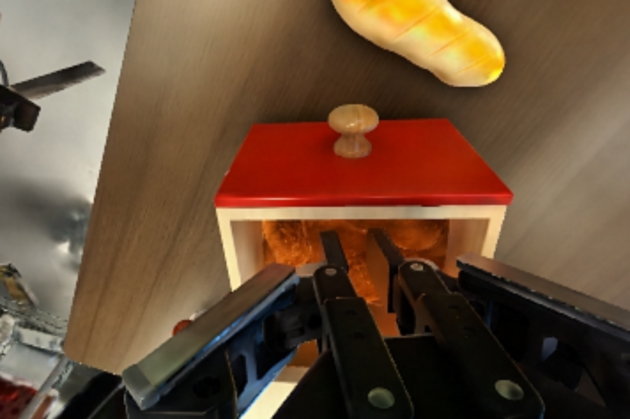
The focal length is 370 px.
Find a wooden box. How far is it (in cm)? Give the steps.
Pixel: (399, 186)
Edges: (214, 202), (505, 184)
Apparent size = sqrt((505 - 214)**2 + (202 - 184)**2) = 292 px
Real size ~ 11.4 cm
Distance = focal length * real size / apparent size = 370 * 11.4 / 292 = 14.4 cm
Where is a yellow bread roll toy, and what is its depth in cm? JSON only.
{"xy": [384, 11], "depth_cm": 17.4}
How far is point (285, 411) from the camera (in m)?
0.076
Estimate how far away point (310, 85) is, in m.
0.217
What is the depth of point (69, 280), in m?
1.319
